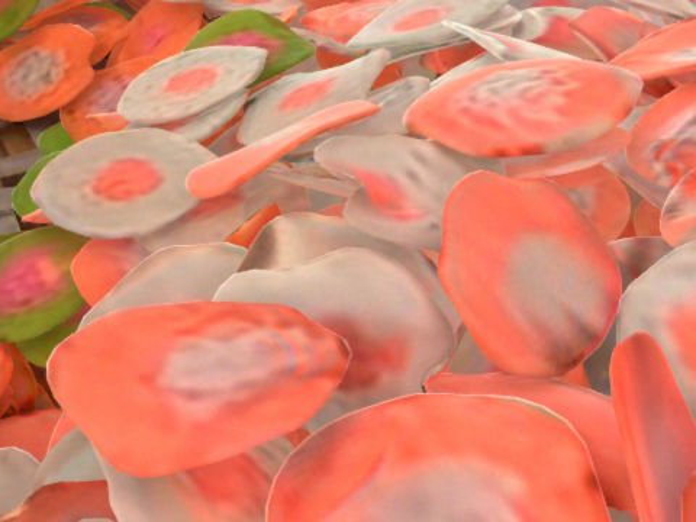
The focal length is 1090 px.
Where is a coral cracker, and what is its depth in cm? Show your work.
Pixel: (531, 116)
Edges: (403, 116), (637, 99)
Size in pixels = √((637 - 403)² + (116 - 99)²) = 235 px
Actual size ≈ 7.2 cm
Depth = focal length · actual size / size in pixels = 1090 · 7.2 / 235 = 33.4 cm
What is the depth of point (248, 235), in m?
0.353
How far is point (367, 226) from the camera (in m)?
0.310
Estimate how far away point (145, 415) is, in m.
0.261
